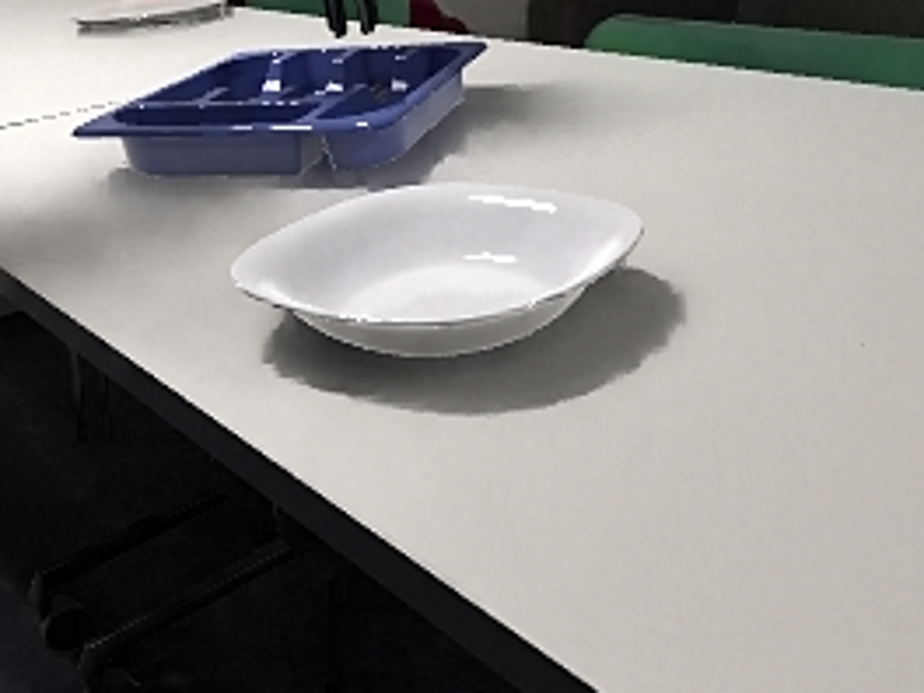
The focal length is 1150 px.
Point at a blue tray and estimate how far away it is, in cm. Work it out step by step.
Location: (225, 117)
Endpoints: (91, 121), (454, 105)
Span in pixels = sqrt((454 - 91)^2 + (121 - 105)^2) = 363 px
Actual span ≈ 32.4 cm
Distance = focal length * actual span / span in pixels = 1150 * 32.4 / 363 = 102.6 cm
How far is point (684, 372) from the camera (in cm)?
55.0
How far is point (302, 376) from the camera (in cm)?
58.6
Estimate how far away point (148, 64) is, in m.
1.504
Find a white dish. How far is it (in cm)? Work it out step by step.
Location: (432, 302)
Endpoints: (231, 269), (612, 269)
Span in pixels = 612 - 231 = 381 px
Actual span ≈ 20.6 cm
Distance = focal length * actual span / span in pixels = 1150 * 20.6 / 381 = 62.2 cm
